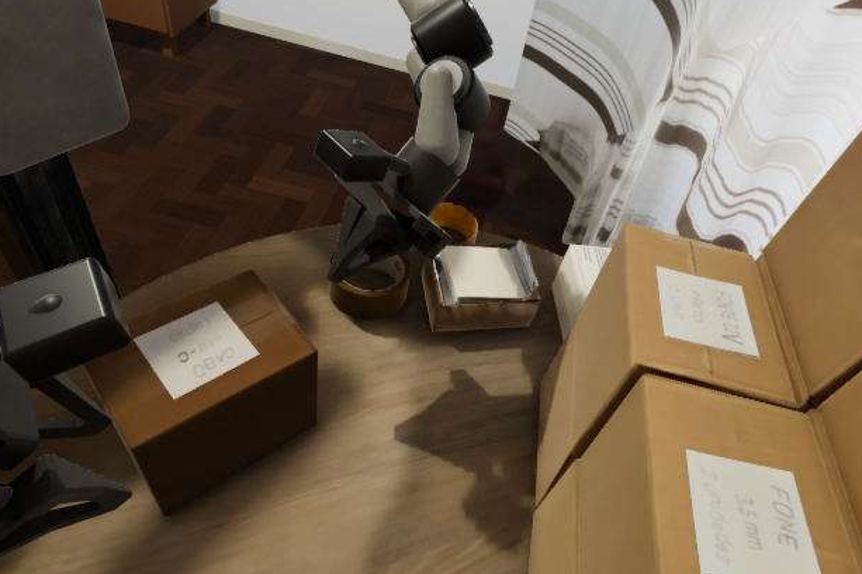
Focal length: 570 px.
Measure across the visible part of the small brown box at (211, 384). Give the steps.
Actual span ~ 16.4 cm
Edges: (162, 305), (258, 461)
Apparent span = sqrt((258 - 162)**2 + (461 - 305)**2) = 183 px
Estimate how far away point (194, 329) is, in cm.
46.4
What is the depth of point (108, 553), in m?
0.457
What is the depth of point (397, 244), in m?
0.519
